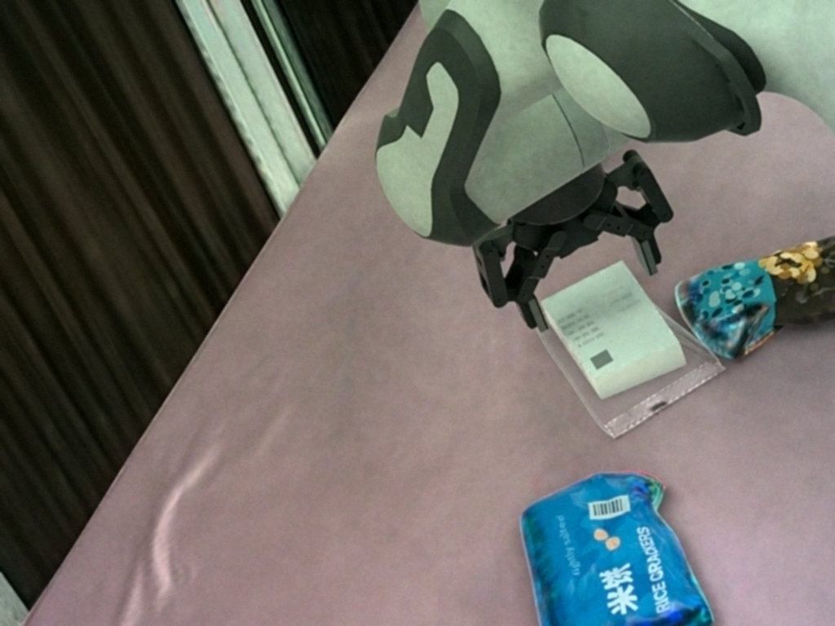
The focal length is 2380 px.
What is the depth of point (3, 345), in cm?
190.4
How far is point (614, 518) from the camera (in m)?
1.63
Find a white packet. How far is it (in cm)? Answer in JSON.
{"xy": [636, 372], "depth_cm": 174.4}
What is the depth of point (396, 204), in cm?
151.1
